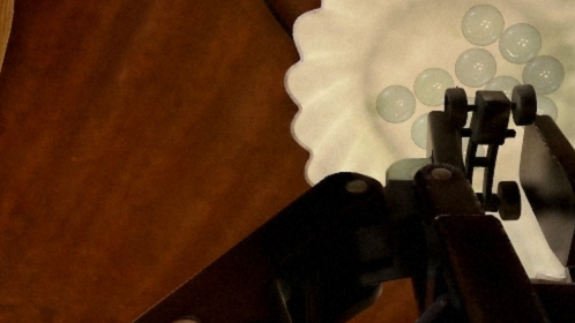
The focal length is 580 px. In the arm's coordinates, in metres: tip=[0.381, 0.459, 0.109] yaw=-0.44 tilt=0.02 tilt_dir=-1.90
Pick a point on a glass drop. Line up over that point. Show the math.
Glass drop: at (475, 72)
Where the gripper would land: (451, 49)
Offset right in the picture ≈ 0.009 m
Offset up in the picture ≈ -0.006 m
Picture right, in the arm's axes = (cos(yaw), sin(yaw)) = (cos(-0.44), sin(-0.44)) = (0.905, -0.426)
Picture up, in the arm's axes = (-sin(yaw), cos(yaw)) = (0.426, 0.905)
Move = offset right × picture right + offset up × picture up = 0.009 × (0.905, -0.426) + (-0.006) × (0.426, 0.905) = (0.006, -0.009) m
Goal = tip + move = (0.381, 0.459) + (0.006, -0.009) = (0.387, 0.450) m
Length of the move = √(0.006² + (-0.009)²) = 0.011 m
Already lined up (within 0.02 m)? 0.011 < 0.02, so yes
